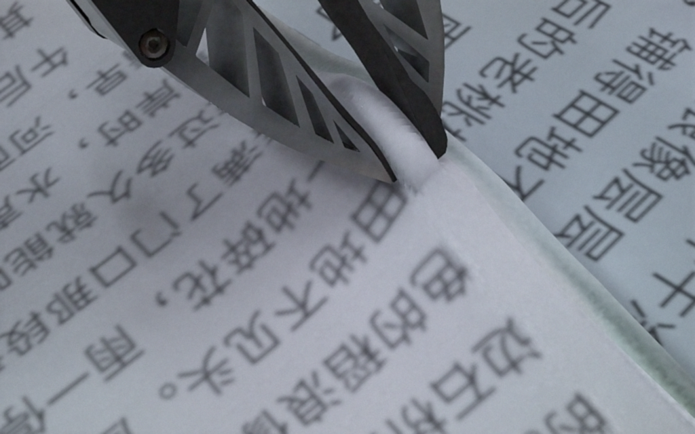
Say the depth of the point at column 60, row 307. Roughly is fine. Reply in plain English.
Looks like 14 inches.
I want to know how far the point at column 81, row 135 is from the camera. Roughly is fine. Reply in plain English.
16 inches from the camera.
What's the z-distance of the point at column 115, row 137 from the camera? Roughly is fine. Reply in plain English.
The point at column 115, row 137 sits about 15 inches away.
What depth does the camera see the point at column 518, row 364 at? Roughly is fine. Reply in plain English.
Looks like 13 inches.
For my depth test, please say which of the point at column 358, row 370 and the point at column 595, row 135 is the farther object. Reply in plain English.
The point at column 595, row 135 is further.
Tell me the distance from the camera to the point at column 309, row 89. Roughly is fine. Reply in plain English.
About 12 inches from the camera.
